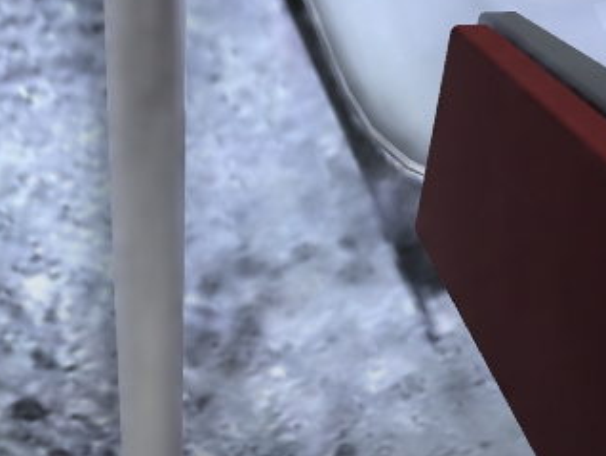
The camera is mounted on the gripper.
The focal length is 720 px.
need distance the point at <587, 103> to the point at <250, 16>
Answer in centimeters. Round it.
Roughly 10cm.

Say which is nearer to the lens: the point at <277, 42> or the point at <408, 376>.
The point at <277, 42>.

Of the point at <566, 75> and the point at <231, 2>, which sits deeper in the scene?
The point at <231, 2>.

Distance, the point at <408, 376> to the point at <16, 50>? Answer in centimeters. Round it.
Roughly 13cm.

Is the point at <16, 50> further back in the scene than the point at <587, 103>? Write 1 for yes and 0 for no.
1

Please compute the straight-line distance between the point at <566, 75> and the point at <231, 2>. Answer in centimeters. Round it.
Roughly 10cm.

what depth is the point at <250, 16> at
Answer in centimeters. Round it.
Roughly 14cm.

